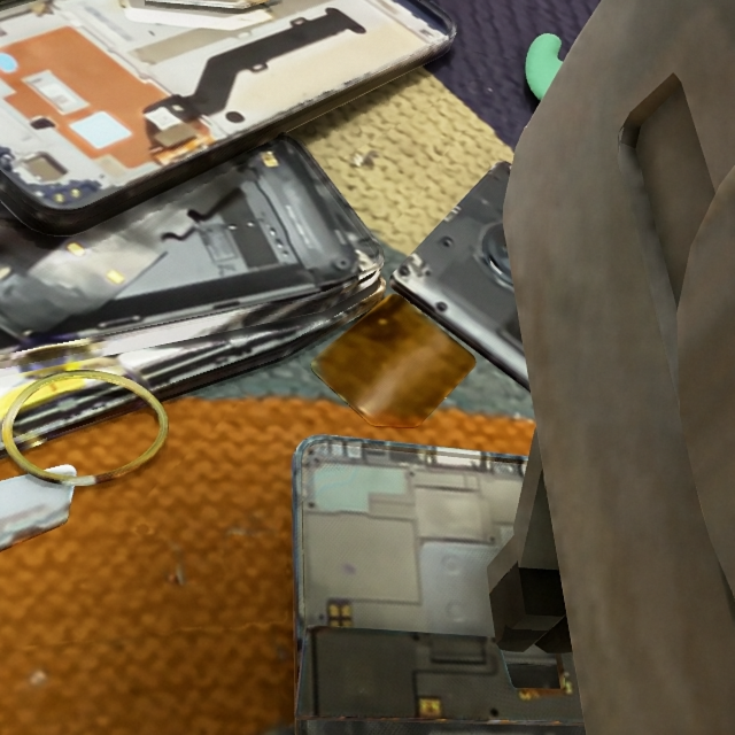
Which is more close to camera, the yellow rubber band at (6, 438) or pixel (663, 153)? pixel (663, 153)
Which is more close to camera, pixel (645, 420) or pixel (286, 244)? pixel (645, 420)
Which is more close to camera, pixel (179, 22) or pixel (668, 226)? pixel (668, 226)
